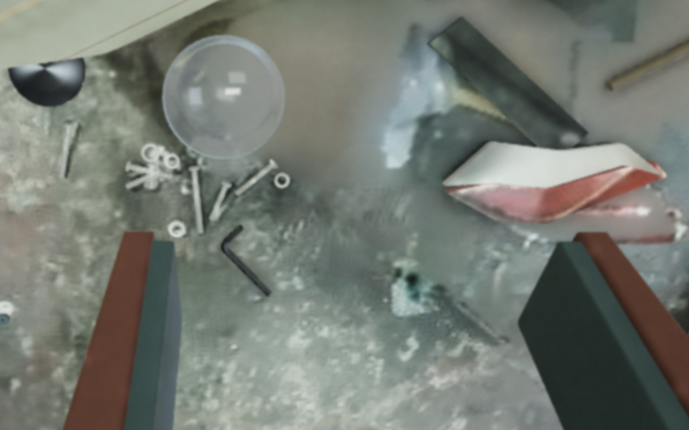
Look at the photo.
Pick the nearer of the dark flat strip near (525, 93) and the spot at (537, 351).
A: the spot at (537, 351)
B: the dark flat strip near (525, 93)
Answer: A
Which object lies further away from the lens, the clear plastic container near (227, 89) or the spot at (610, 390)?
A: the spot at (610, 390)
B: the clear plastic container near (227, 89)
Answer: B
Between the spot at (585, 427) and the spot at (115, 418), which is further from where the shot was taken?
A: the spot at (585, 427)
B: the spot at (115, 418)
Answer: A
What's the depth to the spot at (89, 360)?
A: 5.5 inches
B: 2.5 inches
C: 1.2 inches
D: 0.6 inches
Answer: B
